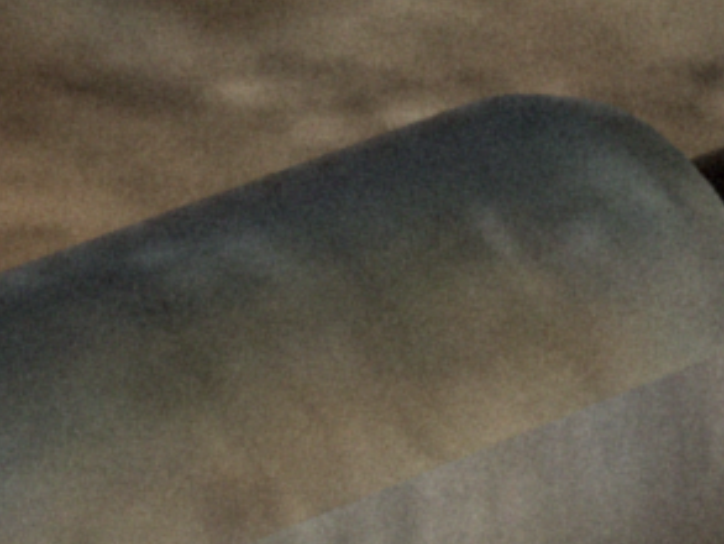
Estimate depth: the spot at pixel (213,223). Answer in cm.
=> 41.3 centimetres
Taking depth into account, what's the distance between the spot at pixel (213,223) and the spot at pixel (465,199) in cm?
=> 2.3 centimetres
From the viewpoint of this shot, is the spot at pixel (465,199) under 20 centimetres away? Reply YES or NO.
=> NO
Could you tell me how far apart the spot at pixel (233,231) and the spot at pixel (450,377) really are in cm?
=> 2.5 centimetres
